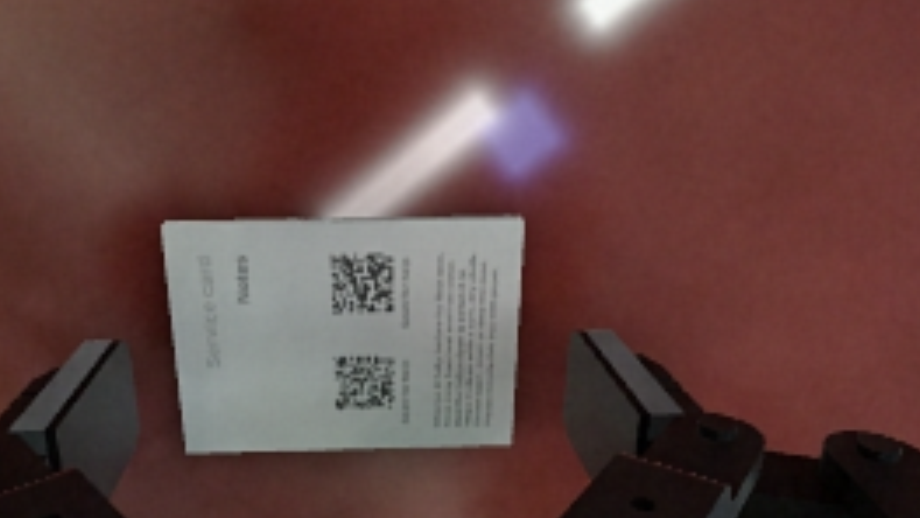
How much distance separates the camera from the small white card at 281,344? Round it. 16 cm
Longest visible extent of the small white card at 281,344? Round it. 7 cm
